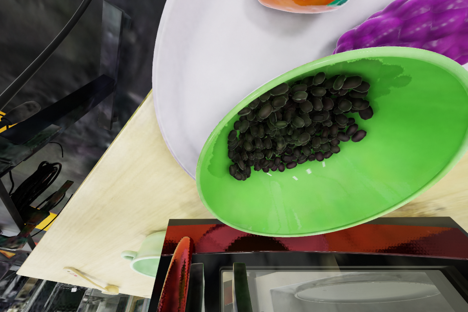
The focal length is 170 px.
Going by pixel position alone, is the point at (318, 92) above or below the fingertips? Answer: Above.
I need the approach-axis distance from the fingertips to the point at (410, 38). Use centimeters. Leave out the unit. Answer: 4.7
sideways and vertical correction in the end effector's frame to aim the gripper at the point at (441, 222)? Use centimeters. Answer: 29.2 right; 5.5 down
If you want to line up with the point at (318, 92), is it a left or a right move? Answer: right
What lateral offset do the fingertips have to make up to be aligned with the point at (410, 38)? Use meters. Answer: 0.102 right
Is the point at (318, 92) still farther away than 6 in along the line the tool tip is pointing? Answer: No.
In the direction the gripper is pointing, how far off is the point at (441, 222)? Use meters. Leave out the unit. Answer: 0.100
